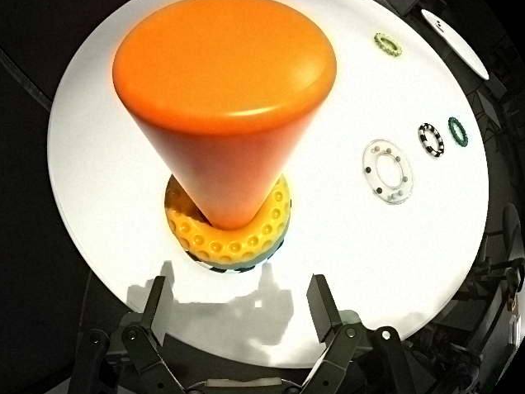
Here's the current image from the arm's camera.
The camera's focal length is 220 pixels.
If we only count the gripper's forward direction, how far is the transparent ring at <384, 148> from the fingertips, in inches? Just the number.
4.7

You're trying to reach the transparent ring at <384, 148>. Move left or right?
right

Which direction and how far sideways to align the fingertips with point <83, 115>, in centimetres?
left: 21.9

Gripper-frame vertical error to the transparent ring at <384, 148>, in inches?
up: 2.4

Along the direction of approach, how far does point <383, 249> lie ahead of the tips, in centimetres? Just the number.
6.0

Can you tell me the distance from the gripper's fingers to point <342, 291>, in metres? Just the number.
0.135

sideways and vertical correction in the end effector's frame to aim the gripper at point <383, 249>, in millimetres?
right: 167; down: 41

